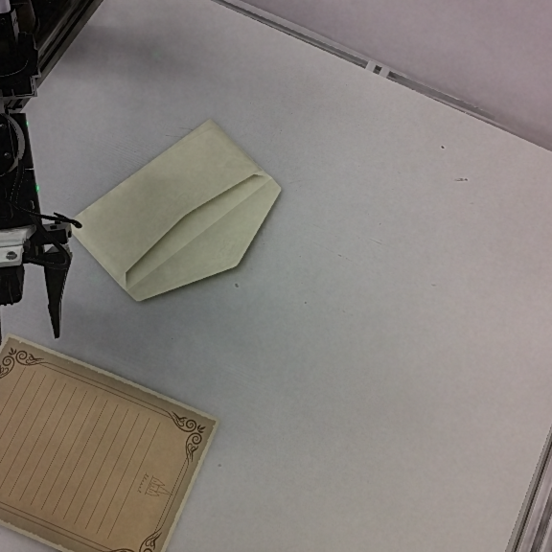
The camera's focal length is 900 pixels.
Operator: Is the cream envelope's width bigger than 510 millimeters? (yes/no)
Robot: no
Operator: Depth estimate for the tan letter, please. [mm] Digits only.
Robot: 925
